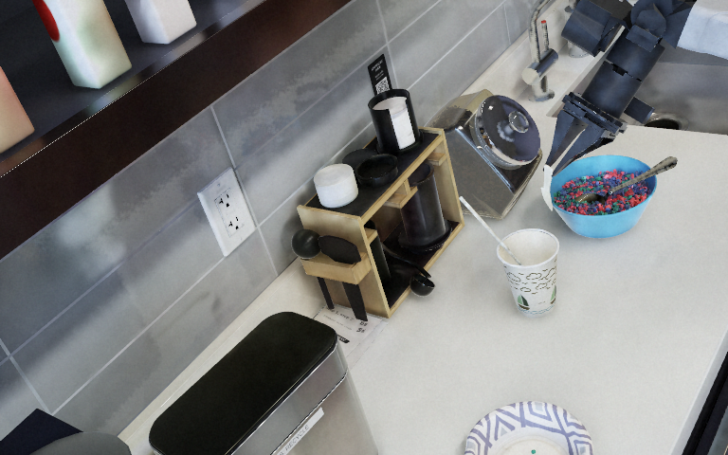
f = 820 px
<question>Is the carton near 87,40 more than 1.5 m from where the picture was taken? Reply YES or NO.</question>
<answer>NO</answer>
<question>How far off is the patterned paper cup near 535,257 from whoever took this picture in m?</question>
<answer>1.22</answer>
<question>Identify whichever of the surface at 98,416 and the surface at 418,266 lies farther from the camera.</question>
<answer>surface at 418,266</answer>
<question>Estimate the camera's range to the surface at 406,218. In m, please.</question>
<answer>1.35</answer>
